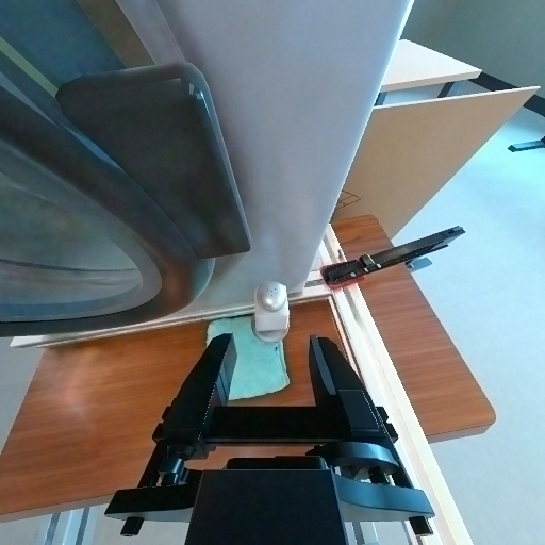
The spot at pixel [132, 315] closer than the spot at pixel [136, 517]? Yes or no?
no
Identify the one closer to the camera: the spot at pixel [303, 227] or the spot at pixel [400, 248].
The spot at pixel [303, 227] is nearer the lens.
Depth order question: does the spot at pixel [147, 61] come after the spot at pixel [109, 430] going away from the camera? Yes or no?
no
